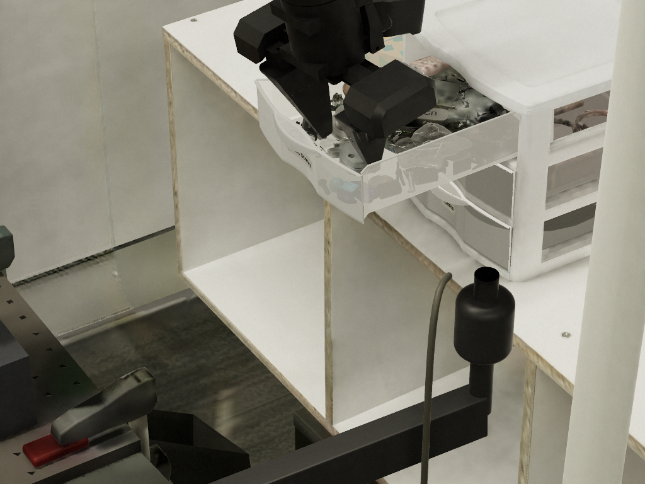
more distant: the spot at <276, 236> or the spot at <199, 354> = the spot at <199, 354>
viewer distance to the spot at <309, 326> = 2.1 metres
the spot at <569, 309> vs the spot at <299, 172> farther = the spot at <299, 172>
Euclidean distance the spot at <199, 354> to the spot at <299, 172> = 0.8 metres
